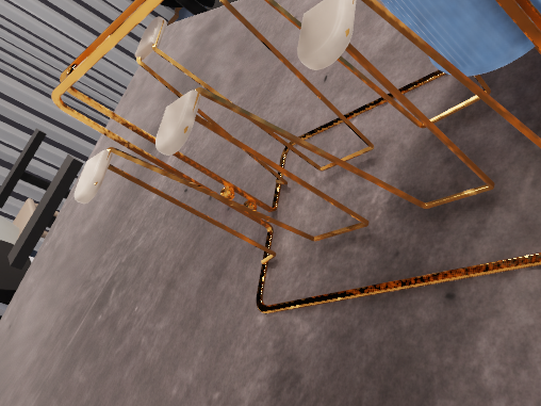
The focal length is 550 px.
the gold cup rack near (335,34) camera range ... 156 mm
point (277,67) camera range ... 506 mm
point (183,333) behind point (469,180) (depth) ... 156 mm
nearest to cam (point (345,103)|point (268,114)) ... Point (345,103)
